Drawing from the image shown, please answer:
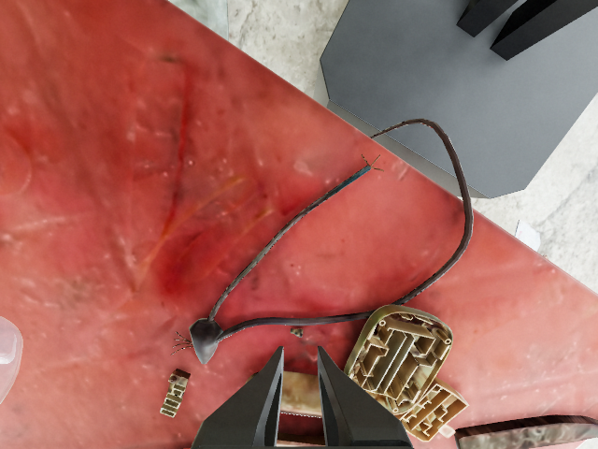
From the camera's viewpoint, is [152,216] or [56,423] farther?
[56,423]

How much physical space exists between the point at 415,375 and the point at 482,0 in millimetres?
641

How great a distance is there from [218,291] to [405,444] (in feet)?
0.40

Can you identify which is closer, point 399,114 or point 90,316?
point 90,316

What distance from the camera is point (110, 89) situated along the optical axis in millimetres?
116

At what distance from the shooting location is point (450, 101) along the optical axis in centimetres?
46.7

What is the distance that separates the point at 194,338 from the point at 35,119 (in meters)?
0.17

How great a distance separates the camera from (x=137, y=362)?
15.2cm

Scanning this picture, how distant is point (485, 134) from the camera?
481 mm

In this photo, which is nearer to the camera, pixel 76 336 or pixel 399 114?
pixel 76 336

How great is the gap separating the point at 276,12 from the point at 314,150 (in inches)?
32.84

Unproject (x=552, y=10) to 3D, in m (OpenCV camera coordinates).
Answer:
(0.438, -0.369, 0.344)

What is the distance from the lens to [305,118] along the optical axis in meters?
0.12

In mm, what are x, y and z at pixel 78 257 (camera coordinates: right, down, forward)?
(-151, 23, 136)

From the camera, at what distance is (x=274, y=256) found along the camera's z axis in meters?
0.14

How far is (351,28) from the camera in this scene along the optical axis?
0.44 metres

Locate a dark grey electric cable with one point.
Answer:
(206, 330)

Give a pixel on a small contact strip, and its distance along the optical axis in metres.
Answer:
(177,391), 0.151 metres

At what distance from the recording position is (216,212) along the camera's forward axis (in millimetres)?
130
